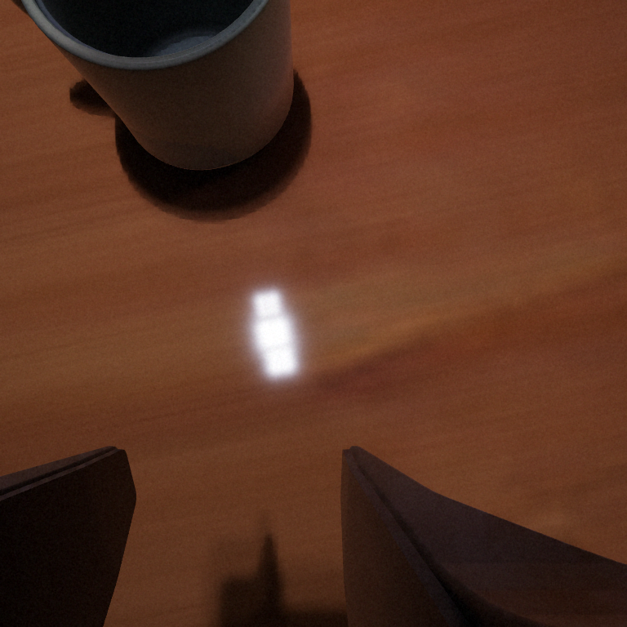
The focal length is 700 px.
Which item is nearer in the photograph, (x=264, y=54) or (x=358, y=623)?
(x=358, y=623)

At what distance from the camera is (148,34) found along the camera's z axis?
11.42 inches

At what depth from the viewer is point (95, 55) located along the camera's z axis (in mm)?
197

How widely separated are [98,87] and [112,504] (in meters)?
0.17

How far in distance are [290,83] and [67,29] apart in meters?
0.09

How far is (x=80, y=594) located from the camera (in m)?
0.08

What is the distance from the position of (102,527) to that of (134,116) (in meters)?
0.18

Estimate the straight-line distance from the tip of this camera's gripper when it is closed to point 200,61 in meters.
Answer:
0.14

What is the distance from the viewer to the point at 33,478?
7.2 cm

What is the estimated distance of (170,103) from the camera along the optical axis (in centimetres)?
22.1

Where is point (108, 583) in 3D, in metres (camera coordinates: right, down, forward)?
(-0.027, 0.036, 0.093)

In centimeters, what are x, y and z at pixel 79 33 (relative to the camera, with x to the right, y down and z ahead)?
(-8.1, -9.6, 24.1)

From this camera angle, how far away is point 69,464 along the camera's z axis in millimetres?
82

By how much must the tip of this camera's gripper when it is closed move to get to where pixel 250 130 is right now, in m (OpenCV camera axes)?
(-0.012, -0.093, 0.161)

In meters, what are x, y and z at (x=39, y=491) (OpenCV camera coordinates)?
(-0.028, 0.018, 0.071)

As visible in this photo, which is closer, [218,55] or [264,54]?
[218,55]

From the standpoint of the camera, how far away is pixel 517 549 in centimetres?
4.5

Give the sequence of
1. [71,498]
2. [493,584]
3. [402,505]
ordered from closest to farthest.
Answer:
1. [493,584]
2. [402,505]
3. [71,498]

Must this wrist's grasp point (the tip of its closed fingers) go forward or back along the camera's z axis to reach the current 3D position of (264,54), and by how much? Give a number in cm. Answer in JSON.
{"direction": "forward", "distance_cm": 11.9}

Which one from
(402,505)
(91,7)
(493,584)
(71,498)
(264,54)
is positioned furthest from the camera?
(91,7)

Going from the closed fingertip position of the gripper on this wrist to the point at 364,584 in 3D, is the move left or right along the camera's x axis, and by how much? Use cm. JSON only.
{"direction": "right", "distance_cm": 1.7}

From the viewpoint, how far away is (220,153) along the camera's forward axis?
273mm

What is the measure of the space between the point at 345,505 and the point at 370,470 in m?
0.02

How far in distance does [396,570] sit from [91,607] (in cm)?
5.4

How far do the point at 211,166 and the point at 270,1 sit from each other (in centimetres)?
9.2

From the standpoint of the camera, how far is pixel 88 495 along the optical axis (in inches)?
3.34

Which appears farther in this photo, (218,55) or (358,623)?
(218,55)
